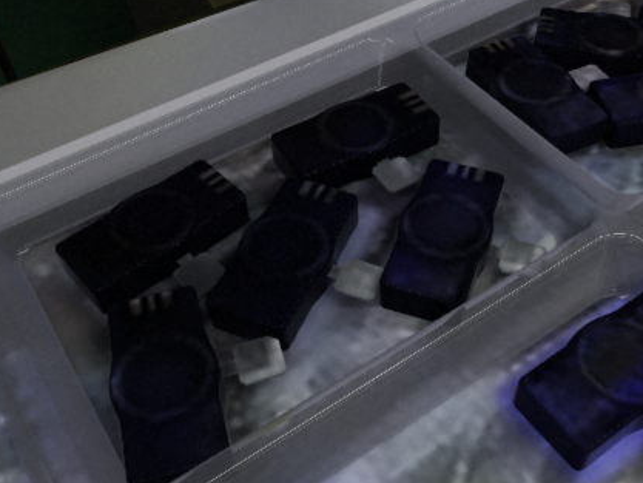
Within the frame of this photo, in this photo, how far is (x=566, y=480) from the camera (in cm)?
11.2

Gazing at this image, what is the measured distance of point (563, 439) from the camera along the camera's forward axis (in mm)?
110

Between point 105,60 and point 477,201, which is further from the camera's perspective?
point 105,60

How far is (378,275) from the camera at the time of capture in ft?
0.44

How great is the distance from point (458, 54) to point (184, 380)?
4.16 inches

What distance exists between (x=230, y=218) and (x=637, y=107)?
0.09 m

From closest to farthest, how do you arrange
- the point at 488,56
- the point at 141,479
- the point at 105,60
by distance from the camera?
the point at 141,479
the point at 488,56
the point at 105,60

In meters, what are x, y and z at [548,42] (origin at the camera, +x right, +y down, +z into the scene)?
(0.052, -0.045, 0.169)

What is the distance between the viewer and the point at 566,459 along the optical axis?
0.368ft

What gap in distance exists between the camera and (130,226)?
0.14 meters

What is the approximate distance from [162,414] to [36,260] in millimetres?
48

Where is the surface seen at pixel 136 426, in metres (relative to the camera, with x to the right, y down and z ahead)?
(-0.027, 0.027, 0.113)

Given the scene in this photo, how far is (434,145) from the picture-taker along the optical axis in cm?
15.9

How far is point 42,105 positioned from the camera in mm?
200

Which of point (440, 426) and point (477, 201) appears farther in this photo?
point (477, 201)

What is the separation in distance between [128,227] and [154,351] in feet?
0.09

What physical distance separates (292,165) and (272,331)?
1.50 inches

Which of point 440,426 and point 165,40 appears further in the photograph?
point 165,40

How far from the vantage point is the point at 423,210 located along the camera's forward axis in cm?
13.8

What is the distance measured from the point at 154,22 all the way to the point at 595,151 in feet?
4.21

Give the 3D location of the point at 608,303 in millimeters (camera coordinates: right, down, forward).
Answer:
(51, 11, 132)

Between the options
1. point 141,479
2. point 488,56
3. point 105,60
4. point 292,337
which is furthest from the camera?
point 105,60

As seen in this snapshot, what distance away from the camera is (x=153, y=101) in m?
0.20
